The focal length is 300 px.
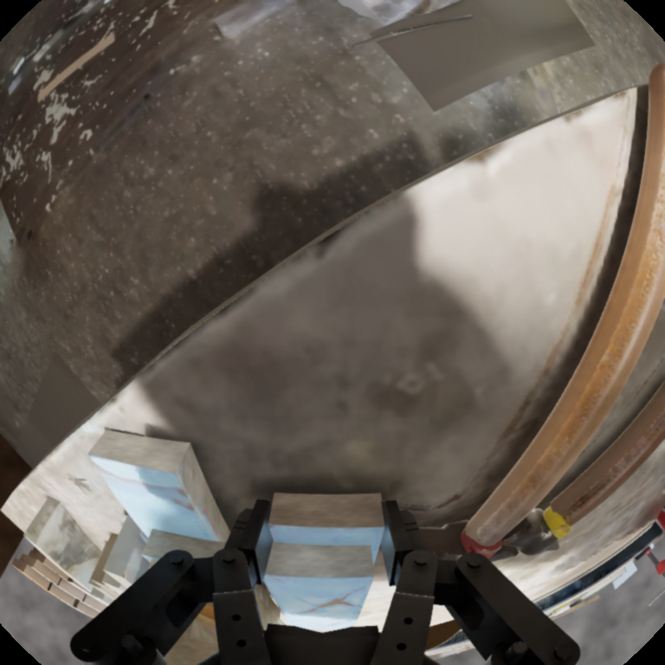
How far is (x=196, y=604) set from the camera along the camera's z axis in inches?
2.80

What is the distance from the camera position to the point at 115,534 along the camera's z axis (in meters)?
0.17

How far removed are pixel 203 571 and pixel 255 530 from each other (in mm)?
28

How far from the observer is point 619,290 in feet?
0.25

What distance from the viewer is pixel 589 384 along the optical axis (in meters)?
0.09

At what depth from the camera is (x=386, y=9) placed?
0.56 metres

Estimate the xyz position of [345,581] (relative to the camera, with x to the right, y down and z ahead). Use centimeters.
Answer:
(0.6, 11.2, 10.5)

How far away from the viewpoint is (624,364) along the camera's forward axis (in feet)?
0.25

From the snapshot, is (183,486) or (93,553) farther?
(93,553)

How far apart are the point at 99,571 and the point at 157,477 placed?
0.17m

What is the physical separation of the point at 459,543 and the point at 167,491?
5.85 inches

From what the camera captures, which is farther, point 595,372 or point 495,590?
point 595,372

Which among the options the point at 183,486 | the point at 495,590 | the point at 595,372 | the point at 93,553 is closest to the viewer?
the point at 495,590

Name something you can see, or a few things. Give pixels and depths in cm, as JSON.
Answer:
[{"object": "hammer", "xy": [623, 452], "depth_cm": 11.2}, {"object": "long dark bar", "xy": [546, 601], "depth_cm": 32.5}, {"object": "marbled block", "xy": [320, 571], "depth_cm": 10.6}]

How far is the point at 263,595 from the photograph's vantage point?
15.1 cm

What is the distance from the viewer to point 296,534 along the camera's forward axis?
0.12 m

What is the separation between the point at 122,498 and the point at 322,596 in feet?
0.38

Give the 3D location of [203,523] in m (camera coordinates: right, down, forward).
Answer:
(-0.062, 0.093, 0.119)
